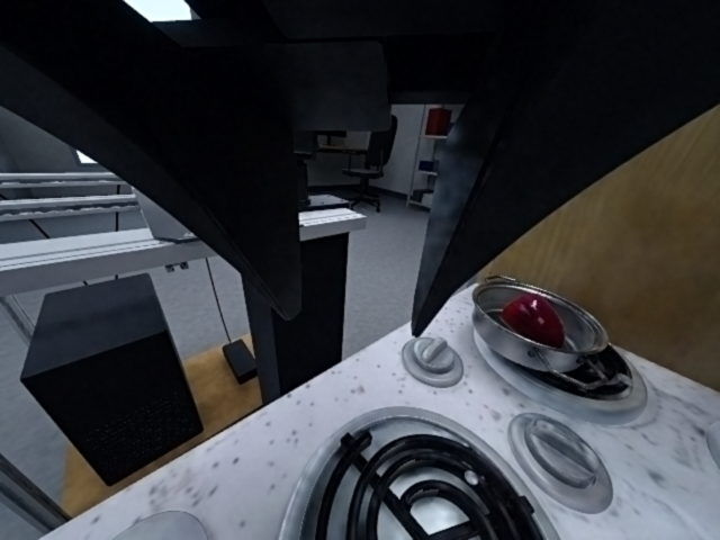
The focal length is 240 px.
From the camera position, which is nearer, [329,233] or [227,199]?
[227,199]

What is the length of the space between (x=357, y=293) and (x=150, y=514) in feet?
4.355

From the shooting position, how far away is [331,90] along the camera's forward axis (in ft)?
0.220

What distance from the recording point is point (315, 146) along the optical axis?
33.7 centimetres

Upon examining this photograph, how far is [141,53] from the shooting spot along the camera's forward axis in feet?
0.138

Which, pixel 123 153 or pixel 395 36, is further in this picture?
pixel 395 36

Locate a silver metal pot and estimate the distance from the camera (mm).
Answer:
(577, 331), 216 mm

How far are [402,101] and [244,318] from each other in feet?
4.116

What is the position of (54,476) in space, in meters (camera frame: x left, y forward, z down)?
(0.753, 0.599, 0.509)

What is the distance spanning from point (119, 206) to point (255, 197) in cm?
43.5

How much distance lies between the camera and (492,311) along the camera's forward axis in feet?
0.848

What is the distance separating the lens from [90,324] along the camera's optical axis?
0.414 meters

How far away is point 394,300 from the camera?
4.587 feet

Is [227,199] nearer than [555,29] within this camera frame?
No

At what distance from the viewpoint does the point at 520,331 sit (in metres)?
0.210

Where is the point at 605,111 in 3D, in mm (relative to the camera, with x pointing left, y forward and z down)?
(-27, 26, -17)

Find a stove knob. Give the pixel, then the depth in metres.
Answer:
(551, 444), 0.149 metres

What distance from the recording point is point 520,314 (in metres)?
0.207

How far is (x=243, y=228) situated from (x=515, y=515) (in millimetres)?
173
